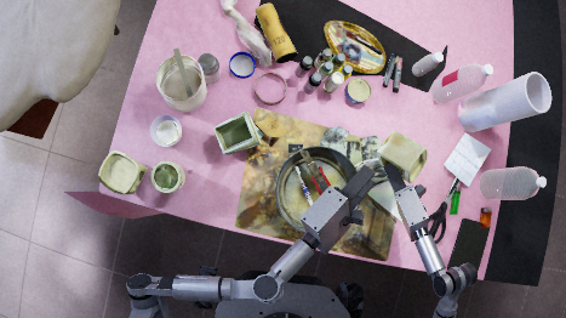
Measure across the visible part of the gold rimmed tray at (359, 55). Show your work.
True span ≈ 18.8 cm
Opposite edges: (324, 32), (385, 62)
Span in the image = √((385 - 324)² + (62 - 32)²) = 68 px
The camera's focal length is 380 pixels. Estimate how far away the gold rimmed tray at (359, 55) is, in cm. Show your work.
Distance = focal length × true span / span in the image = 380 × 18.8 / 68 = 105.1 cm
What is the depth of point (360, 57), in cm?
98.7
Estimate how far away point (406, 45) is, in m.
1.007
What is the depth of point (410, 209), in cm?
72.6
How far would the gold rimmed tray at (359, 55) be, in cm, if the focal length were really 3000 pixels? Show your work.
Distance = focal length × true span / span in the image = 3000 × 18.8 / 68 = 829.4 cm
